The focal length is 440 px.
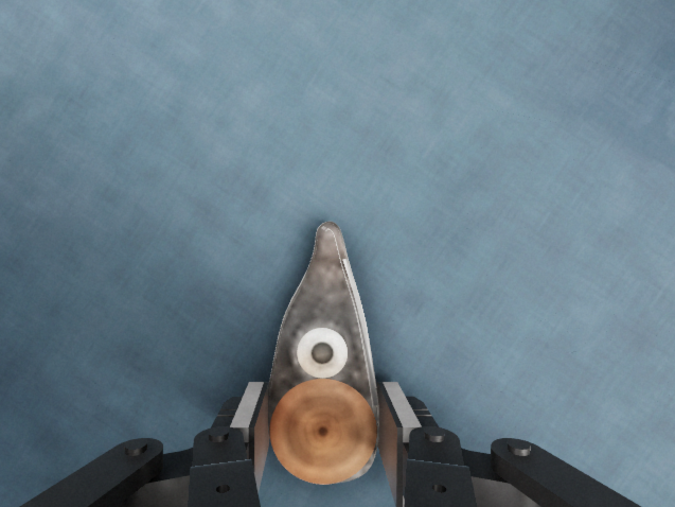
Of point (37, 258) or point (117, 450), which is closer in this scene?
point (117, 450)

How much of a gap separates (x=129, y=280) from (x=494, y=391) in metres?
0.137

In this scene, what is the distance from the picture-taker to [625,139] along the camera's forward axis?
16.0cm

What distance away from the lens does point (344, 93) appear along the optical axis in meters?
0.156

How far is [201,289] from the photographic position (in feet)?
0.520

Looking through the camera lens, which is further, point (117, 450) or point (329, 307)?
point (329, 307)

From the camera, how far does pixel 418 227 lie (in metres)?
0.160

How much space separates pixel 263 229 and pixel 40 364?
0.095 meters

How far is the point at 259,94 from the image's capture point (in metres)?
0.155

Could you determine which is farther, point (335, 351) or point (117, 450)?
point (335, 351)

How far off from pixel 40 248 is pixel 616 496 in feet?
0.592

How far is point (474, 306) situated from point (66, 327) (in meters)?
0.147

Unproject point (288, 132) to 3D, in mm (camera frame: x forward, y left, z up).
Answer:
(156, 18, 43)

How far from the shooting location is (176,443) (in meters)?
0.161

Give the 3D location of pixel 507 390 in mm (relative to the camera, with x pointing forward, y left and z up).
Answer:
(164, -60, -48)

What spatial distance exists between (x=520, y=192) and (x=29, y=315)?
0.598 ft

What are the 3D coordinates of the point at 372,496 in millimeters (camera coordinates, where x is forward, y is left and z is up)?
(165, -12, -87)

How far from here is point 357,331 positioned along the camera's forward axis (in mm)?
148

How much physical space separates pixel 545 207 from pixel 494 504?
0.325ft

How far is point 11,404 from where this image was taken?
6.25 inches

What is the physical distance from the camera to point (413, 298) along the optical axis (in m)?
0.161
